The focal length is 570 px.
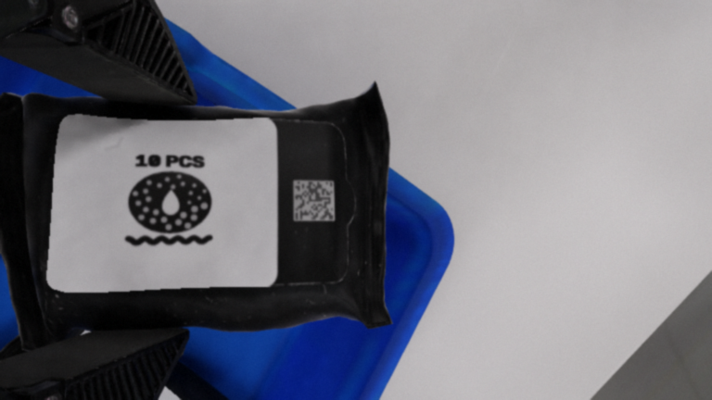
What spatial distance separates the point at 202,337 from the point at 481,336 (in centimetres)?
19.6

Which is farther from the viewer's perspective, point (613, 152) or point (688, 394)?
point (688, 394)

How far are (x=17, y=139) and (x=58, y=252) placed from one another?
0.156ft

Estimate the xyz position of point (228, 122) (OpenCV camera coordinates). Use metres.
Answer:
(-0.040, -0.024, 0.180)

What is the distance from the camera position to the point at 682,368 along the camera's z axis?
5.450 feet

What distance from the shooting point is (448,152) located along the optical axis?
37.5 cm

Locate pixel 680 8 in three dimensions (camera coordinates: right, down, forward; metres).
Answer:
(0.251, -0.148, 0.439)

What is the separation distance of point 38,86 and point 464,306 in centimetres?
29.0

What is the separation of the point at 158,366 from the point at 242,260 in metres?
0.038

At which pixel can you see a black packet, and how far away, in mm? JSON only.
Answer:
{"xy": [127, 184], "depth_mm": 165}

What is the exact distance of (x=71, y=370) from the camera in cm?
12.8

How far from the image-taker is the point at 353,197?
0.192 metres

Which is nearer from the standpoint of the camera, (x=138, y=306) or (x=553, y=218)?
(x=138, y=306)

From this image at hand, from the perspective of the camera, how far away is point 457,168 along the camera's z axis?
38.0 centimetres

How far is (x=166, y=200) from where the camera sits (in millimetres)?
167

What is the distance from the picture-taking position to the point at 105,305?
0.167 m

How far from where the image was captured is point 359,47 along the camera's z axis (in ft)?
1.121
